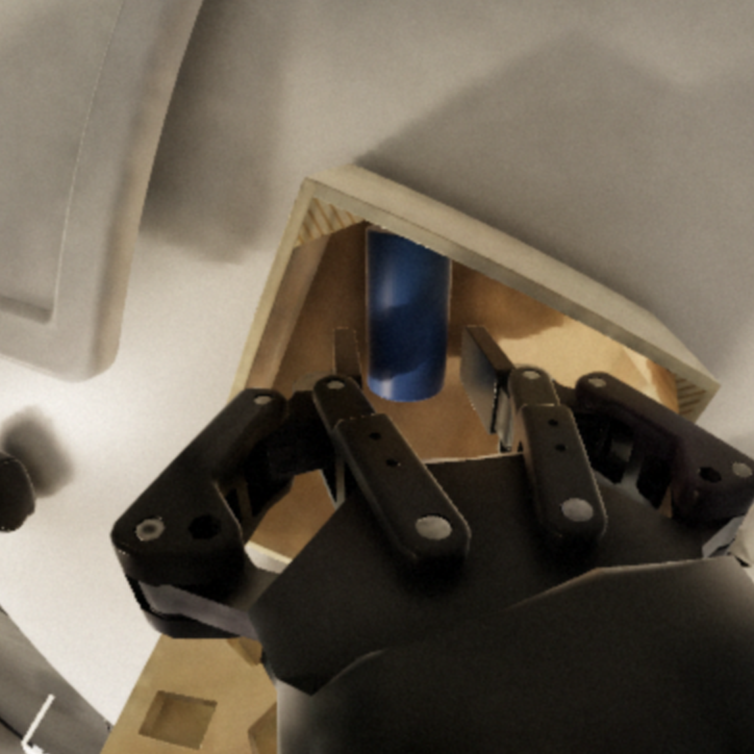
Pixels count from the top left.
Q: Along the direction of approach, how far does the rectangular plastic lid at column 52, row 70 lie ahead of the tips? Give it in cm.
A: 0.8 cm
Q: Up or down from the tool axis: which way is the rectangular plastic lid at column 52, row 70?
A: up
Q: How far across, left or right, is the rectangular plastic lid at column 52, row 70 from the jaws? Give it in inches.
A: left: 4.9 in
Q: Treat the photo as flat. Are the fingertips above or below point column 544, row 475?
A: above
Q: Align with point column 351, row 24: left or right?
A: left
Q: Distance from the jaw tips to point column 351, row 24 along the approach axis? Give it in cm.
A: 2.5 cm
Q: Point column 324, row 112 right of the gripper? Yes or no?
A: no
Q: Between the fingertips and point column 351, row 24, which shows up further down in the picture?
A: the fingertips
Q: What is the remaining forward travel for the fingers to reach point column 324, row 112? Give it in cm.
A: 2.7 cm
